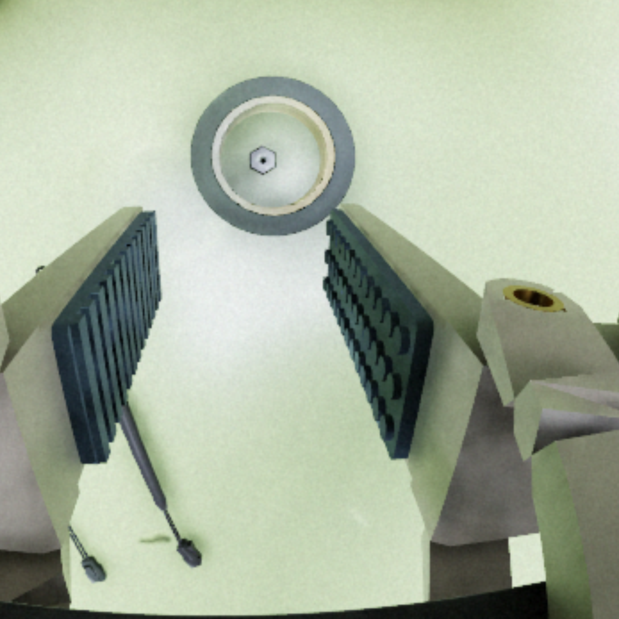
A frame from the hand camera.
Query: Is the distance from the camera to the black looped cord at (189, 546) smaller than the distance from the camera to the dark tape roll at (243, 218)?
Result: No
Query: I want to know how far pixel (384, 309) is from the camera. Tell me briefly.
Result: Pixel (384, 309) has a depth from the camera of 6.1cm.
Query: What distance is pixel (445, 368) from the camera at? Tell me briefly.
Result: The camera is separated from pixel (445, 368) by 4.9cm.
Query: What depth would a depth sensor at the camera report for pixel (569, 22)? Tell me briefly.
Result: Pixel (569, 22) sits 18.8cm from the camera.
